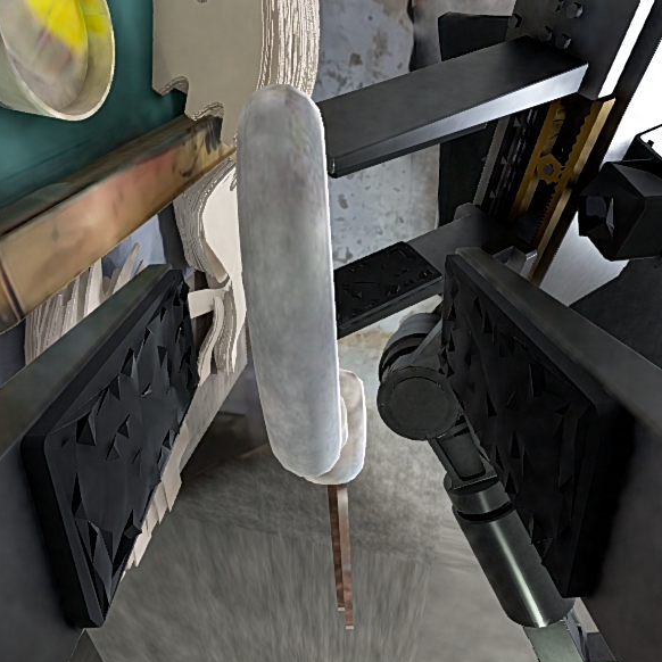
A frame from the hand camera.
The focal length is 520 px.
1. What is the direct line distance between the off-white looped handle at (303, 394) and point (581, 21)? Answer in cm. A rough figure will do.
14
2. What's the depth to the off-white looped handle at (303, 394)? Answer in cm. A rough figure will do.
9
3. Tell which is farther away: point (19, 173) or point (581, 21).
point (19, 173)
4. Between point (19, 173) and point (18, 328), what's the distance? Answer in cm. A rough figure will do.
9
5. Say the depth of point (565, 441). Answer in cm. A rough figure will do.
5
